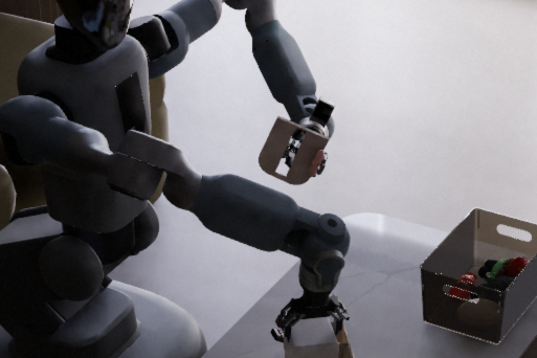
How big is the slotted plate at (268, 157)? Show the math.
Actual size ≈ 12.1 cm
Opposite edges: (265, 141), (320, 165)
Size in pixels = √((320 − 265)² + (165 − 141)²) = 60 px
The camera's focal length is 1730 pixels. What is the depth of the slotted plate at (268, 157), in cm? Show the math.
Distance = focal length × actual size / size in pixels = 1730 × 12.1 / 60 = 348.9 cm
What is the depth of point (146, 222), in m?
3.717
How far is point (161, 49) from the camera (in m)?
3.610
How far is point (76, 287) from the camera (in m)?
3.595
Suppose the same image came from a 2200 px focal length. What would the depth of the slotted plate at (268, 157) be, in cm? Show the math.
Distance = focal length × actual size / size in pixels = 2200 × 12.1 / 60 = 443.7 cm
